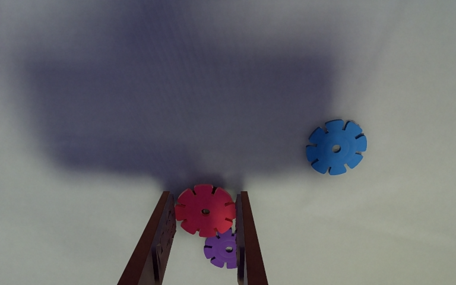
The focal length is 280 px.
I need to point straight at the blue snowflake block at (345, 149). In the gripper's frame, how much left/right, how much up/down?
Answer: 3.0 inches to the right, 1.2 inches up
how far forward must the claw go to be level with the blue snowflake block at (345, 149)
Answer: 0.6 inches
